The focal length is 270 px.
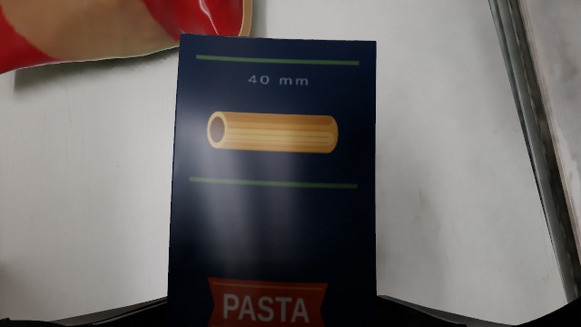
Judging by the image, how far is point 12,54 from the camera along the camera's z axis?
0.652 feet

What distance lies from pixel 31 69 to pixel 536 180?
479mm

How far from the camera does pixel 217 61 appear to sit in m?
0.10

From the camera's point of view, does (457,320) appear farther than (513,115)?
No

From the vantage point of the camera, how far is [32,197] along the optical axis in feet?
0.75

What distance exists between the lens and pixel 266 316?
0.288 ft

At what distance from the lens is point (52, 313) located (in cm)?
21.8

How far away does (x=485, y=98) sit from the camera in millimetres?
250

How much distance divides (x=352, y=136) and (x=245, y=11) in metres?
0.17

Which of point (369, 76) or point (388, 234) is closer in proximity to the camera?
point (369, 76)

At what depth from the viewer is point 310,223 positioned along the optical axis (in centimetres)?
9.2

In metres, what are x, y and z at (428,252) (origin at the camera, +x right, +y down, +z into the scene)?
(0.118, 0.076, 0.231)

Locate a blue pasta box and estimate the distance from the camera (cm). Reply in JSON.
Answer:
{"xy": [245, 184], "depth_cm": 9.3}

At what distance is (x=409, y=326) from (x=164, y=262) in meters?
0.20

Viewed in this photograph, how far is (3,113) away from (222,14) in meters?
0.21

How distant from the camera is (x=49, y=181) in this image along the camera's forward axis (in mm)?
230

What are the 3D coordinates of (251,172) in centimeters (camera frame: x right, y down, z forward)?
(-1.3, 0.3, 9.4)

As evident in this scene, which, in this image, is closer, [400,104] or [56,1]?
[56,1]
